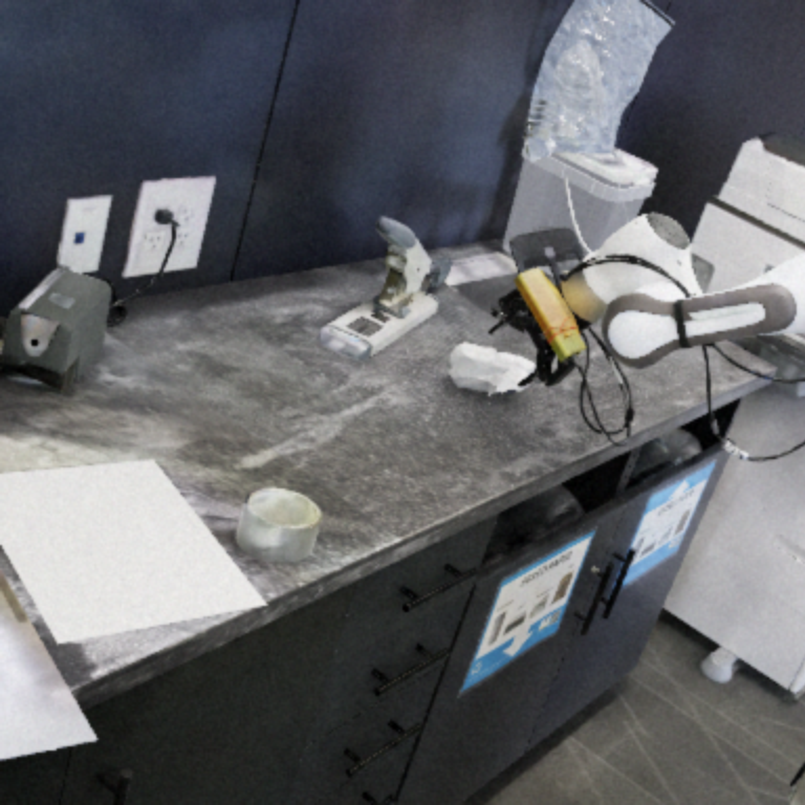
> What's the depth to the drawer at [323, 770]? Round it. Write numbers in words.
one hundred seventy-three centimetres
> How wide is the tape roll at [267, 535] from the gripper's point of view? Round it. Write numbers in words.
nine centimetres
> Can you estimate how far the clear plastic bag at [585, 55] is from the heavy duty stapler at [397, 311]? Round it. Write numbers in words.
sixty-eight centimetres
